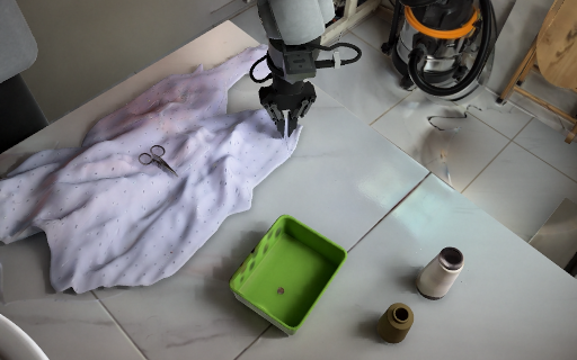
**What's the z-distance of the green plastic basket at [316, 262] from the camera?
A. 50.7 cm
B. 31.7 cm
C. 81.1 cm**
C

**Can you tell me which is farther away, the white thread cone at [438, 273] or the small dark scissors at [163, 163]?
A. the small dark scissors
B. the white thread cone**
A

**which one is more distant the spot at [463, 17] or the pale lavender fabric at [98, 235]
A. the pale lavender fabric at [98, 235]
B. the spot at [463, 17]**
B

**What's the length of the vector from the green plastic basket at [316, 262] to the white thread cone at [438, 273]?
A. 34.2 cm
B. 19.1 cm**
B

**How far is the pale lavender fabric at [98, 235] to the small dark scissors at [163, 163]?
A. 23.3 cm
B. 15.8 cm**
B

